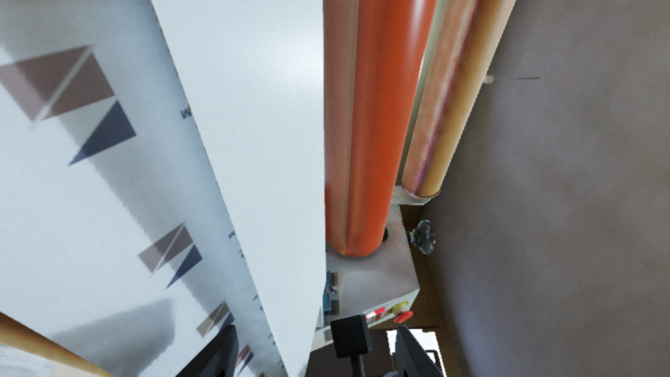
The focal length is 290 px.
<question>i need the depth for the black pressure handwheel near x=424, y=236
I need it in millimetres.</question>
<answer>626 mm</answer>
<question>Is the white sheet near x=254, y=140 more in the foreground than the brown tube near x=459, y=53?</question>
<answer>Yes</answer>
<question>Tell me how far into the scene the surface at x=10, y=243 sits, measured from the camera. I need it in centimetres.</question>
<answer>6.2 cm</answer>
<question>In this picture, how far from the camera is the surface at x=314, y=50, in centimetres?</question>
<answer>14.1 cm</answer>
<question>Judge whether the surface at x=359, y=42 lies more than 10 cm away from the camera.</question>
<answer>Yes</answer>
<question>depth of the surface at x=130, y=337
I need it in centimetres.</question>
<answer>9.9 cm</answer>
